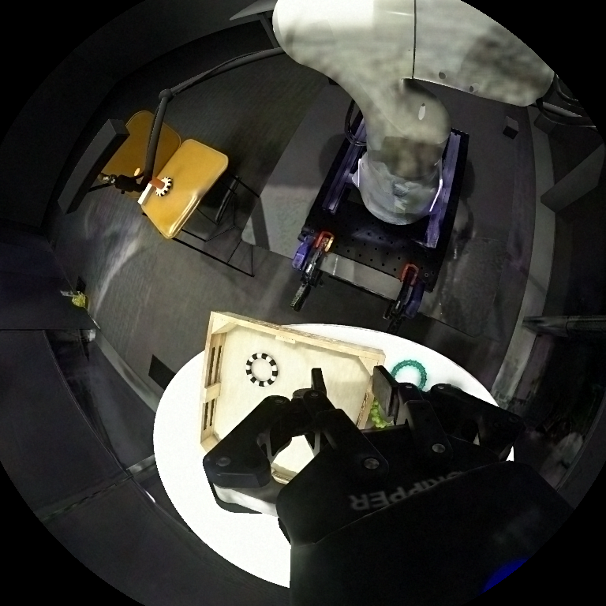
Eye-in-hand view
Input: At what distance from the camera does the chair at <183, 195> appear?
Output: 873 mm
Input: Any idea how far the striped ring at <265, 356> is from the chair at <183, 195>?
Output: 878 mm
Input: Judging from the image, how far is the point at <106, 127> from the point at <453, 395>?
Output: 434 mm
Input: Is the striped ring at <265, 356> nearer than 500 mm to the camera or not? True or false?
Output: True
Input: Let me know the depth of the point at <454, 196>.
Output: 407 mm
